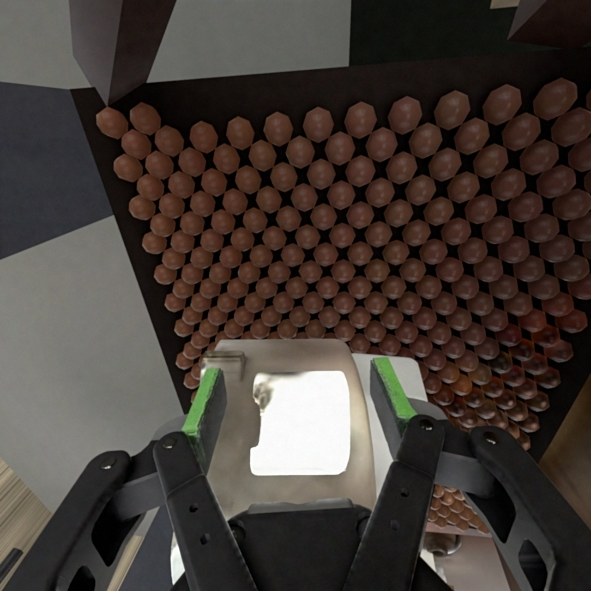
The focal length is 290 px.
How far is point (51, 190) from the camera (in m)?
0.30
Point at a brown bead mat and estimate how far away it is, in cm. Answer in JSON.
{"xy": [423, 190], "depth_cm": 18.5}
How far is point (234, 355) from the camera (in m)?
0.18
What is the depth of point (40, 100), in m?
0.30
